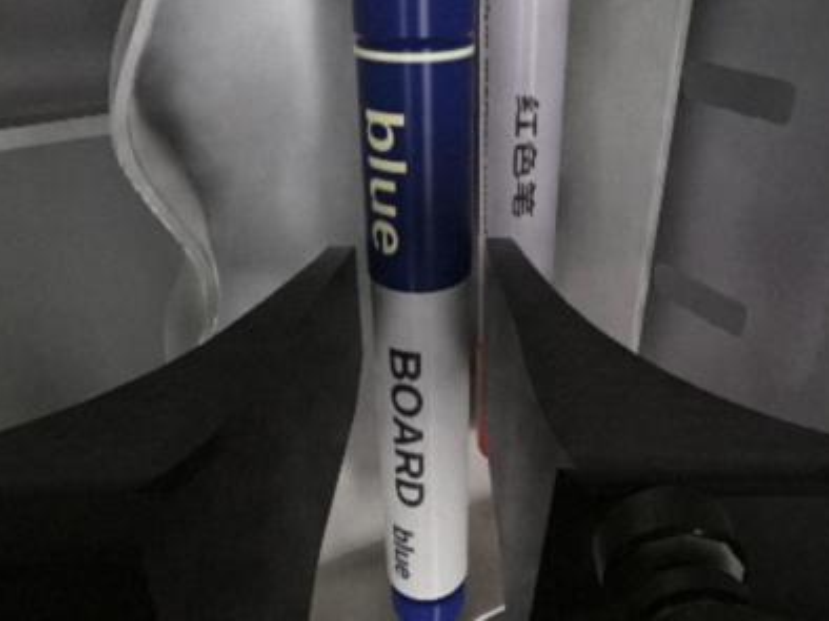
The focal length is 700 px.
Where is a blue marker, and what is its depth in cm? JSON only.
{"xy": [421, 331], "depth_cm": 10.3}
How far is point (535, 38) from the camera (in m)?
0.117
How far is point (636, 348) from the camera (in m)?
0.144
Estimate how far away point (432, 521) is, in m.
0.119
